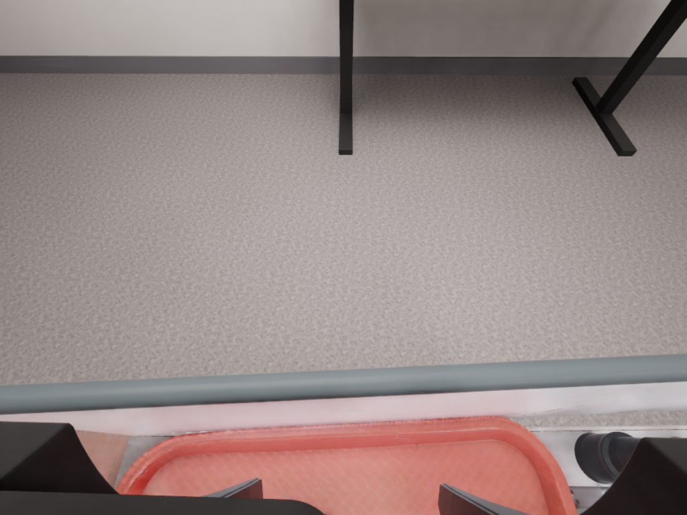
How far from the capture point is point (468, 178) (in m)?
1.544

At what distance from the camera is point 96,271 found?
1281 millimetres

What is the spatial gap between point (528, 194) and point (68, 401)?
1.710 m

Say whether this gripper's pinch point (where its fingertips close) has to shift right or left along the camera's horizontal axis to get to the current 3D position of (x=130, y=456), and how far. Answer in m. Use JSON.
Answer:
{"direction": "left", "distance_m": 0.215}

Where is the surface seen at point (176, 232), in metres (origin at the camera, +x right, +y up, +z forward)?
(-0.714, 0.107, 1.382)

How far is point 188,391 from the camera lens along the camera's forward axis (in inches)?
4.03

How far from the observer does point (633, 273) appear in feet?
4.177

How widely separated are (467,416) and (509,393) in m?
0.137

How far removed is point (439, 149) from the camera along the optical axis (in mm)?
1654

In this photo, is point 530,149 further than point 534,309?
Yes

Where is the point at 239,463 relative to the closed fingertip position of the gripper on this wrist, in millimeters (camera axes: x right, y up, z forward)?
(-104, -102, 178)

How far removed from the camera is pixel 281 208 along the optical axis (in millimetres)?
1451

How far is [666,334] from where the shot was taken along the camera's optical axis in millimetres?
1143

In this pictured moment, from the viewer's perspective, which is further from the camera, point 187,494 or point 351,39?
point 351,39

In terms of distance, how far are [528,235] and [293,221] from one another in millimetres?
1002

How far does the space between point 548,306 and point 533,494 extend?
3.518 feet

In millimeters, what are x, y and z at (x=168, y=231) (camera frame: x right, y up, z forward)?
(-747, 113, 1385)

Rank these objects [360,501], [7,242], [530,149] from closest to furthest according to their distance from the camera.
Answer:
[360,501]
[7,242]
[530,149]

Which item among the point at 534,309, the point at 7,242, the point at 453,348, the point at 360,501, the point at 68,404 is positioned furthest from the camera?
the point at 7,242

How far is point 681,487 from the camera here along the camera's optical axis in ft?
0.133

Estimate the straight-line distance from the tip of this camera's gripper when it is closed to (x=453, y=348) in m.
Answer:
1.076

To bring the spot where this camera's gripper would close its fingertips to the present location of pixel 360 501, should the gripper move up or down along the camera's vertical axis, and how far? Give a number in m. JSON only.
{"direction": "down", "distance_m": 0.127}

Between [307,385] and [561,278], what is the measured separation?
144.2cm

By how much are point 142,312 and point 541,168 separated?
1860 millimetres

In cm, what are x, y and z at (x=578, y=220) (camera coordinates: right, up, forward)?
(102.4, 16.2, 141.2)

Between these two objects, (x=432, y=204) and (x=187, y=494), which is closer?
(x=187, y=494)

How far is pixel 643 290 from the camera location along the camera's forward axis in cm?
123.5
